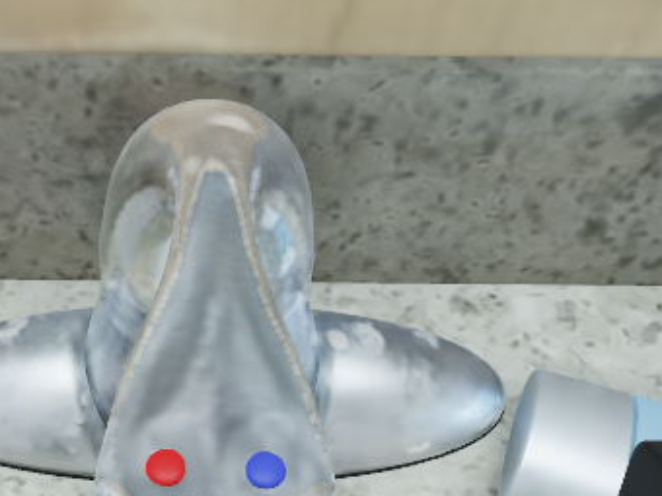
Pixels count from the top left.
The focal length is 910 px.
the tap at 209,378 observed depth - 10 centimetres
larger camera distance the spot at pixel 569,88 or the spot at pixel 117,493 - The spot at pixel 569,88
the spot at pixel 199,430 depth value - 9 centimetres
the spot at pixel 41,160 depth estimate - 23 centimetres
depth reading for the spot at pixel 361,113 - 23 centimetres
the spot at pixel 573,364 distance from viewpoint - 27 centimetres
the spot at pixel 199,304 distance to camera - 11 centimetres
